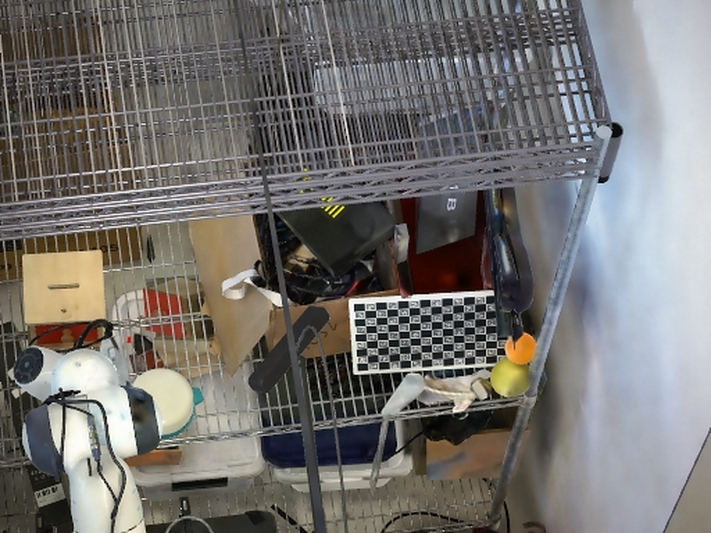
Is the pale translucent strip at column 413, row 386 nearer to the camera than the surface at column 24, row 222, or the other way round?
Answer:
the surface at column 24, row 222
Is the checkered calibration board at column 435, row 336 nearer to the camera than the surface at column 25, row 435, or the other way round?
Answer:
the surface at column 25, row 435
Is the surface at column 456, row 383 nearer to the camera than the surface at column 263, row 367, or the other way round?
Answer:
the surface at column 263, row 367
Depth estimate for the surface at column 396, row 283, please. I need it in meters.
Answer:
4.28 m
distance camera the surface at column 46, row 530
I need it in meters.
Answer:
4.18 m
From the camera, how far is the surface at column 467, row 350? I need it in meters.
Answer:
4.34 m
